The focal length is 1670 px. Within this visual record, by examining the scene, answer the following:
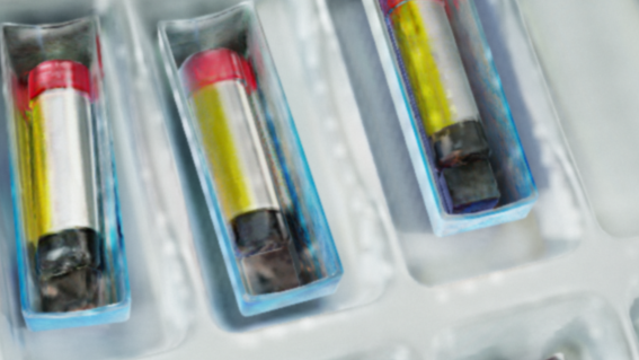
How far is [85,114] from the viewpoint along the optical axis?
43.2 cm

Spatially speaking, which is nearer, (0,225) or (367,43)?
(0,225)

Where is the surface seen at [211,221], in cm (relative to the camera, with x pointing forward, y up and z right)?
(43.5, -1.1, -2.8)

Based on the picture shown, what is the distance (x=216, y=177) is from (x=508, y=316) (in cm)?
8.4

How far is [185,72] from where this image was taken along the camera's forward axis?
0.441 metres

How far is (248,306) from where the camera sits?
0.407m

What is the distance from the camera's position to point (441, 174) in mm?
434

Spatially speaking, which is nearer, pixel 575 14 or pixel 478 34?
pixel 478 34

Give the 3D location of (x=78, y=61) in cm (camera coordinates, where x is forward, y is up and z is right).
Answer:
(44.5, 3.2, -6.4)

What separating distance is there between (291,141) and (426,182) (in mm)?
36

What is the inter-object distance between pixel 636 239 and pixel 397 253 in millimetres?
60

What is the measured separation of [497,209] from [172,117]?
0.296 feet

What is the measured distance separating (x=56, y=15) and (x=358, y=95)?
83mm

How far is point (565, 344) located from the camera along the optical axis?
1.399ft

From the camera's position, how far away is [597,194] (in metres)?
0.445

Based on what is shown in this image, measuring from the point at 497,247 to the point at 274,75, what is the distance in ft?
0.242

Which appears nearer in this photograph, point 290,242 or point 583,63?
point 290,242

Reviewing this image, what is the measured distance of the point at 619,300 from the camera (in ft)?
1.347

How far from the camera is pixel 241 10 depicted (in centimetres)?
43.8

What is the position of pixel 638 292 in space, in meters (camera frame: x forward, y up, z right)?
(0.418, -0.028, 0.080)

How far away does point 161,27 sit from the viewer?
16.96 inches
